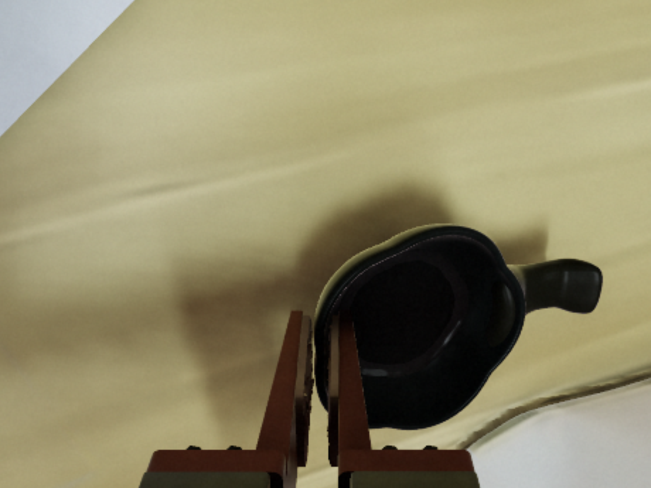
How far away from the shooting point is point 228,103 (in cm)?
19.6

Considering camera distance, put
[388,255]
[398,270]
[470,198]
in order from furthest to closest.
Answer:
1. [470,198]
2. [398,270]
3. [388,255]

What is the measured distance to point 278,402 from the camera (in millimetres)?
150

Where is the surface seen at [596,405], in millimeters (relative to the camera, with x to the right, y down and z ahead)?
(121, 72, 288)

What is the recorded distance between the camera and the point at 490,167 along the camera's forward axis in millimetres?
234

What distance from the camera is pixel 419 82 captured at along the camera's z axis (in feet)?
0.698

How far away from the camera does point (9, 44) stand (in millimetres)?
169

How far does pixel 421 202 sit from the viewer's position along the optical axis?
0.757ft

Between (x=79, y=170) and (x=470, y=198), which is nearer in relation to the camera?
(x=79, y=170)

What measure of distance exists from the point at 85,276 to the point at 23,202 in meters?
0.028

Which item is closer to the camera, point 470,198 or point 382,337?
point 382,337

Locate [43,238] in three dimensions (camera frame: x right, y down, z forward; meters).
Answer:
(-0.081, -0.001, 0.193)

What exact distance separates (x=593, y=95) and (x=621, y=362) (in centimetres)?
13.3

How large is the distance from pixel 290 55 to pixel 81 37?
56 millimetres

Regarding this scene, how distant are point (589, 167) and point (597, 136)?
0.039ft

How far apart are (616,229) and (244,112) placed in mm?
160

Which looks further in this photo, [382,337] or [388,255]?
[382,337]

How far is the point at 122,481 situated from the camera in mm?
236

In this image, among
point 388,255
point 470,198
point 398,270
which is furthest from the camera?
point 470,198

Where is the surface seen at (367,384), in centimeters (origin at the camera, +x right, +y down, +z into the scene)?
(1.4, 4.5, 21.1)

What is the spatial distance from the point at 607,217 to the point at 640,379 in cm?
9.9

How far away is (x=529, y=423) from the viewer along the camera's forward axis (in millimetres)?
279

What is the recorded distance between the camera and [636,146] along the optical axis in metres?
0.252
